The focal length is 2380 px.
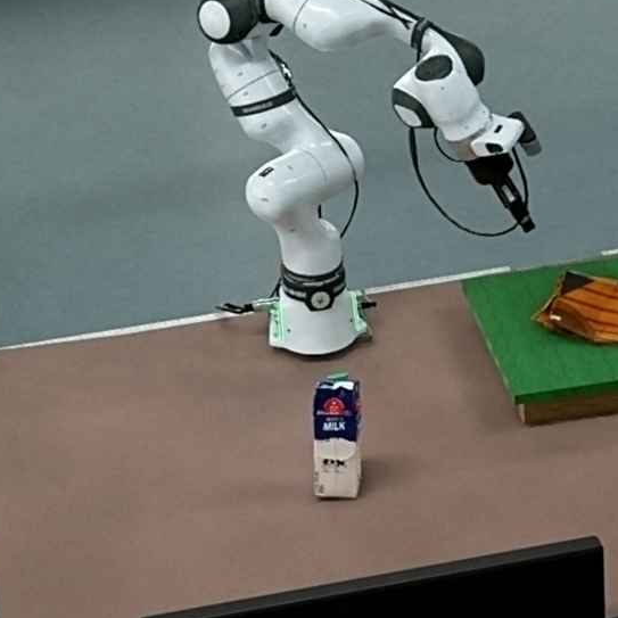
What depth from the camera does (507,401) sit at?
14.124 feet

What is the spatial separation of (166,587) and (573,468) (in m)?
0.742

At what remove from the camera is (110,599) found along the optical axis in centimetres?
385.3

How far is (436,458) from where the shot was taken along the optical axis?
4.153 m

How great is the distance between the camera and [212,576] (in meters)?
3.887

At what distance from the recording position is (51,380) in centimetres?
451.0

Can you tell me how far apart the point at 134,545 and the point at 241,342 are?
0.703 meters

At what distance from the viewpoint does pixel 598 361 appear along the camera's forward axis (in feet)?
13.956

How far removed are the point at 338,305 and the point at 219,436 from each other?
371 millimetres

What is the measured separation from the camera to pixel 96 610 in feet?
12.561

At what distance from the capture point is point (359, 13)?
4186 mm

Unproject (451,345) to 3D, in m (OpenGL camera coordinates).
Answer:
(0.269, -0.069, -4.504)

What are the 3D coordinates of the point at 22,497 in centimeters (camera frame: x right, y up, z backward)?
(-50.0, -32.9, -414.9)

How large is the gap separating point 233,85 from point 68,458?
73.7 centimetres

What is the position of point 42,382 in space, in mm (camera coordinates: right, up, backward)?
(-503, -140, -4505)

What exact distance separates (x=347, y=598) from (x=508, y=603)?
8.41 inches

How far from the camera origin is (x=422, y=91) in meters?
4.051
